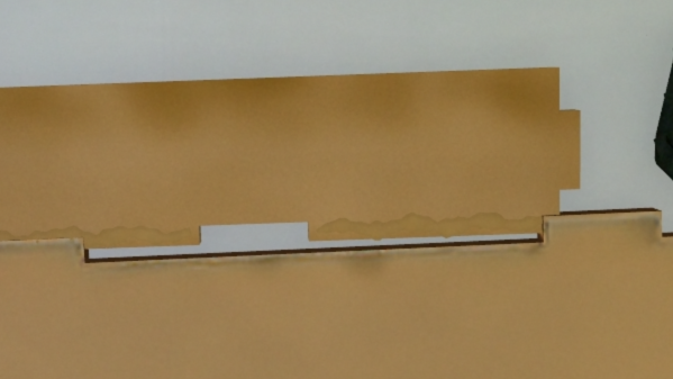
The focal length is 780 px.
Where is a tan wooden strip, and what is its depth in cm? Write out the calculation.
Pixel: (374, 146)
Opposite edges: (249, 78), (254, 223)
Span in pixels = sqrt((254 - 249)^2 + (223 - 78)^2) = 145 px
True span ≈ 1.8 cm
Depth = focal length * true span / span in pixels = 780 * 1.8 / 145 = 9.7 cm
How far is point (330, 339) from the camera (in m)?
0.100
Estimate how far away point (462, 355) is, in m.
0.100
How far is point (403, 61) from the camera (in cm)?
10.0
